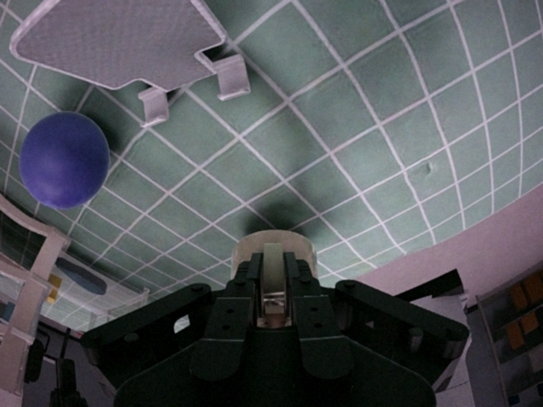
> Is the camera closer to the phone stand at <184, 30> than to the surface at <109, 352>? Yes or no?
no
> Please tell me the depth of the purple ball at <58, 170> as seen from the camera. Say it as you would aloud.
one hundred thirteen millimetres
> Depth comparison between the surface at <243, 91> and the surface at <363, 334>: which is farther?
the surface at <243, 91>
